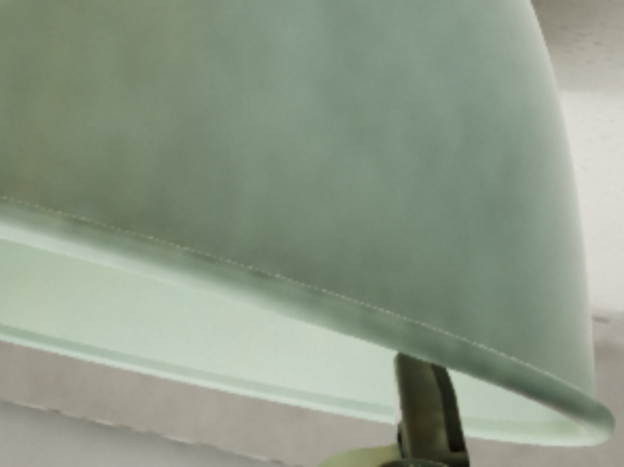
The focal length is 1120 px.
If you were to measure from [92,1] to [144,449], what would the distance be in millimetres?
567

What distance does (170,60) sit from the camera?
9.5 centimetres

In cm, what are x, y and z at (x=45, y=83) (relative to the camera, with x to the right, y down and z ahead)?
(-2.1, -1.2, 9.1)

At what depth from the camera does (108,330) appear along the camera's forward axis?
0.243 meters

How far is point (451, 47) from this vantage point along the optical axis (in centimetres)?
11.6

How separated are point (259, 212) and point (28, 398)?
59.1cm

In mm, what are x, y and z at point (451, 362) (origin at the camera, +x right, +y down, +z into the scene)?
(13, 12, 101)

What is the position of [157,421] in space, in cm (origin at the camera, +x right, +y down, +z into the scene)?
(-8.5, 10.3, 62.1)

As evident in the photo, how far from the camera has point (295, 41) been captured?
10.2 cm

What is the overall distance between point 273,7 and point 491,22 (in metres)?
0.033

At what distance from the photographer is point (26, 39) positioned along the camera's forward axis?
92 mm

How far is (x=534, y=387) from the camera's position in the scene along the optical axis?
109 mm

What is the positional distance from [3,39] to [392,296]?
1.55 inches

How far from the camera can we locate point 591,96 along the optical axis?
10.59 inches

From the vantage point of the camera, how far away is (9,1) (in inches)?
3.66

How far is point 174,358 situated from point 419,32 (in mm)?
143

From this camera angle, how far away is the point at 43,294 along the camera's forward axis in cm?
24.1
